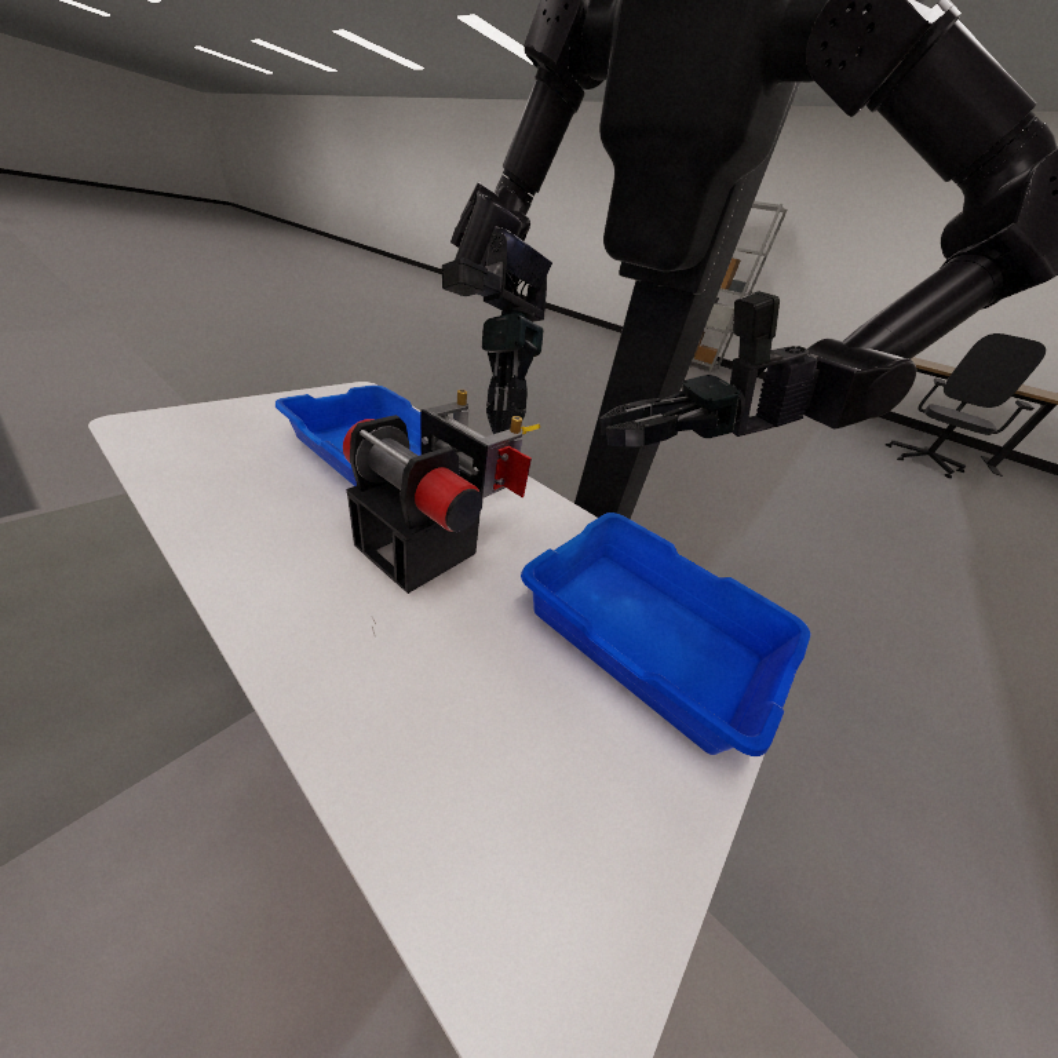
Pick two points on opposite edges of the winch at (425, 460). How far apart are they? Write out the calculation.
Real span ~ 26.7 cm
Edge pixels: (377, 566), (452, 402)
Span in the image = sqrt((452 - 377)**2 + (566 - 402)**2) = 180 px
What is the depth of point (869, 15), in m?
0.456
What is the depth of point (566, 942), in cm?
30.7
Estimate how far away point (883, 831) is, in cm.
112.0
